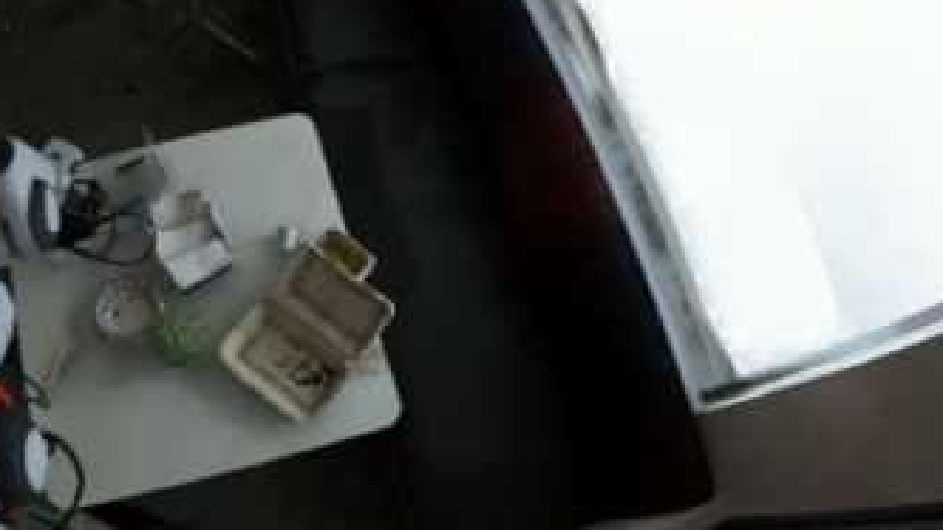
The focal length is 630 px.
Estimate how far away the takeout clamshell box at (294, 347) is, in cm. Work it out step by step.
Real span ≈ 29.0 cm
Edges: (261, 393), (348, 275)
Span in pixels = √((348 − 261)² + (393 − 275)²) = 147 px
Depth = focal length × real span / span in pixels = 630 × 29.0 / 147 = 124.3 cm
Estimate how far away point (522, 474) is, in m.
1.528
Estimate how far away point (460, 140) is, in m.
1.831
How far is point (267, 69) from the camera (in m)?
2.355
